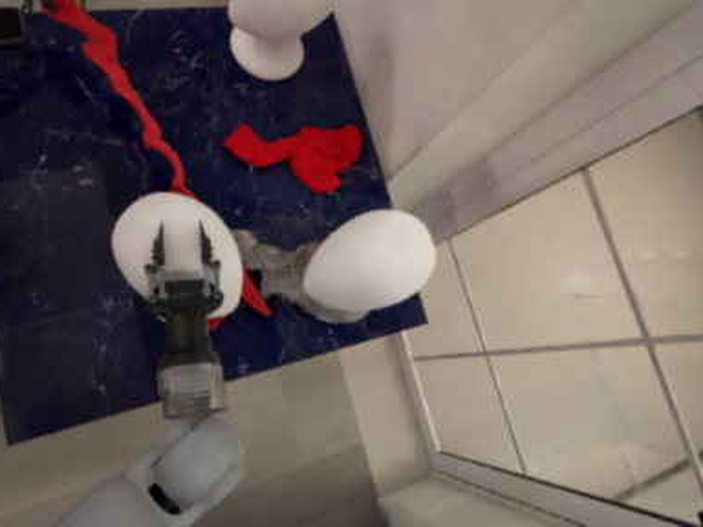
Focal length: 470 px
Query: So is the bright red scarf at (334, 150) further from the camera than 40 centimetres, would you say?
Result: Yep.
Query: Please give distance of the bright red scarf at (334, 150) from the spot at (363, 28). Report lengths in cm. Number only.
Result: 30.6
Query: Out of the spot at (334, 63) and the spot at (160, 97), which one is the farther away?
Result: spot at (334, 63)
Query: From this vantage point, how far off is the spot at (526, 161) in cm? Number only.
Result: 103.9
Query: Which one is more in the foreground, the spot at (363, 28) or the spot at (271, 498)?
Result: spot at (363, 28)
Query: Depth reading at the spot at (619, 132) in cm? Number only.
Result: 83.9
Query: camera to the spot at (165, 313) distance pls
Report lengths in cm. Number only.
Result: 55.9
